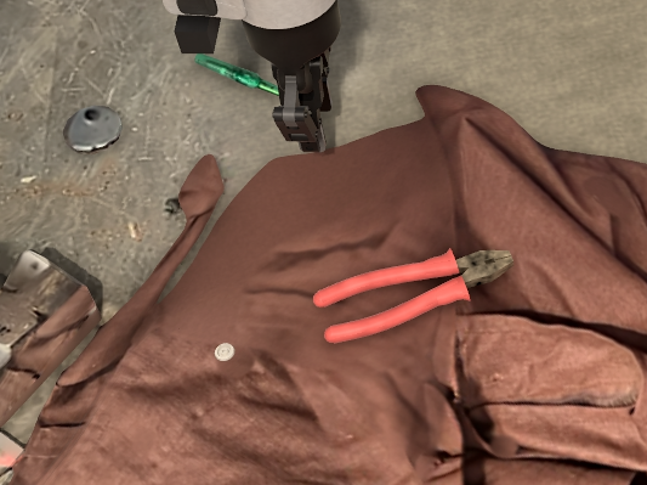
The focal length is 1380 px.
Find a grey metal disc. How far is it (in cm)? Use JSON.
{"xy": [80, 130], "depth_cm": 132.7}
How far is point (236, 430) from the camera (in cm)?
107.5
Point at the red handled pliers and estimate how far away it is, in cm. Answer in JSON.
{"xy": [443, 265], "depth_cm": 112.2}
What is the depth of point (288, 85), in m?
1.07
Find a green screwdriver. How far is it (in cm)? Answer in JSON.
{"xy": [254, 80], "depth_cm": 132.9}
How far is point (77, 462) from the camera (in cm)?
109.2
